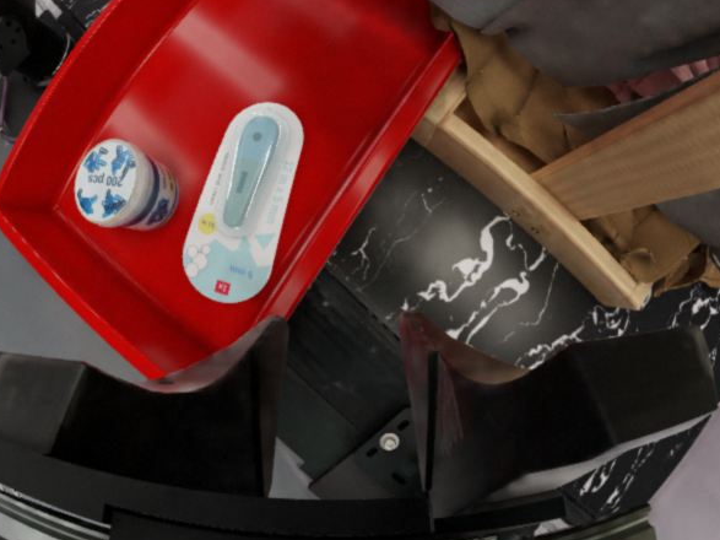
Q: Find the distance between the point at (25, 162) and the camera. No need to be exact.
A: Around 24cm.
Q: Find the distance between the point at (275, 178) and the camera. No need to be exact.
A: Around 30cm.
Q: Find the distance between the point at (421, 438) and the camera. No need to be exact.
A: Around 11cm.
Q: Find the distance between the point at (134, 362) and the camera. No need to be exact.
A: Around 23cm.
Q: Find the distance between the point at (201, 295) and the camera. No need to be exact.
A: Around 30cm.
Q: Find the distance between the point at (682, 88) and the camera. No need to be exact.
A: Around 11cm.
